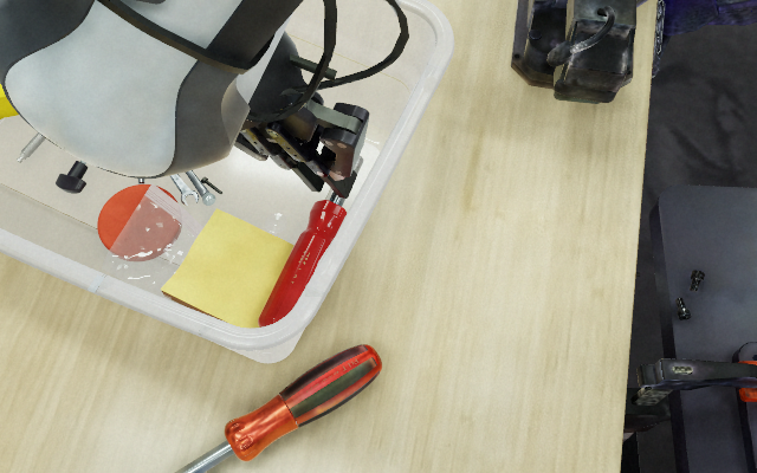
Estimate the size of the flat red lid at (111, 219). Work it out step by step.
Physical size ≈ 4.9 cm
Endpoints: (99, 238), (133, 185)
Size in pixels = √((133 - 99)² + (238 - 185)²) = 63 px
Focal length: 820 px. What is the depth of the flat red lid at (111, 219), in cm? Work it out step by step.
Distance = focal length × physical size / size in pixels = 820 × 4.9 / 63 = 63.8 cm
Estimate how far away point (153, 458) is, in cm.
54.9
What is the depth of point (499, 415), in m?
0.566
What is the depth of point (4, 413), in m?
0.561
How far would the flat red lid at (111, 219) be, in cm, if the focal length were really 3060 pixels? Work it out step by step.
Distance = focal length × physical size / size in pixels = 3060 × 4.9 / 63 = 238.0 cm
